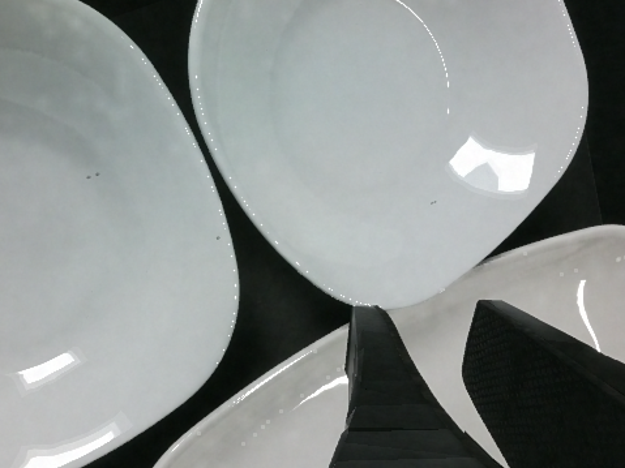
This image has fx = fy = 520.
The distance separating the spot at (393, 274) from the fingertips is 51 mm.
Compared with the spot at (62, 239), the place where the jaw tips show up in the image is lower.
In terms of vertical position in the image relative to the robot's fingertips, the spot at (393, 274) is further up.
